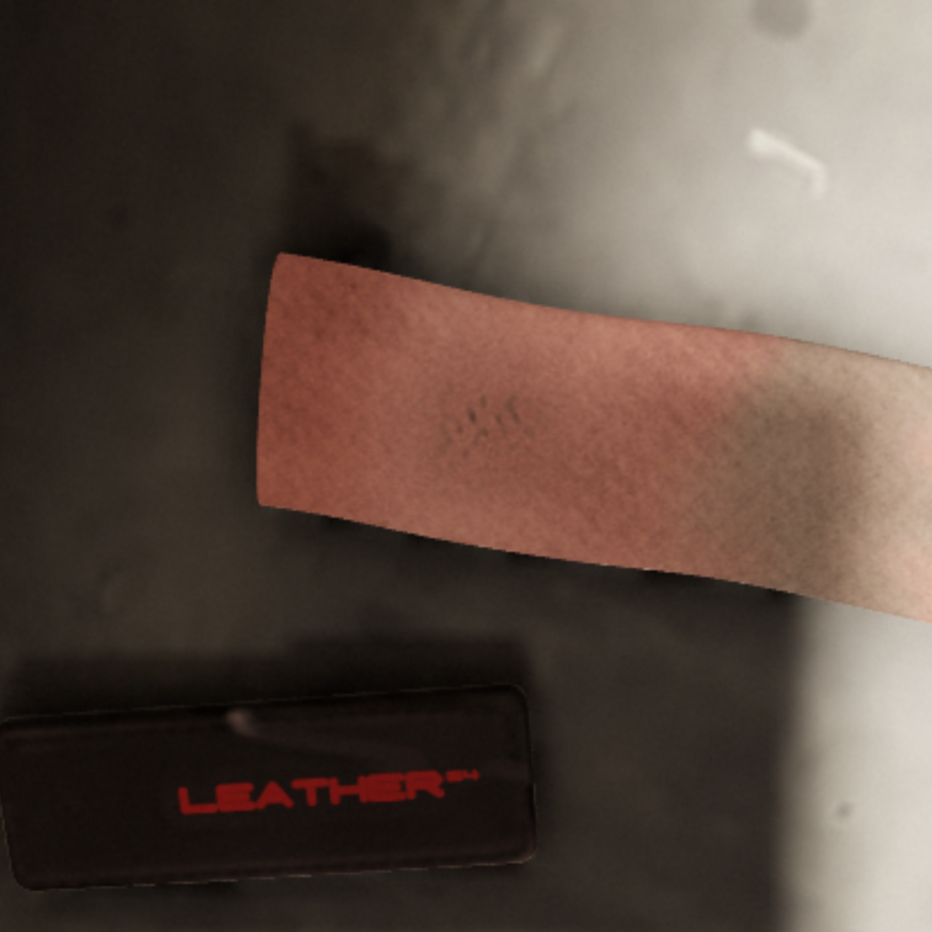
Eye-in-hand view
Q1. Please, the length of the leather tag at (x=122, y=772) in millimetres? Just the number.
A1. 65

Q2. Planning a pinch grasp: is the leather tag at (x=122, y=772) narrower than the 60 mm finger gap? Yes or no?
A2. Yes.

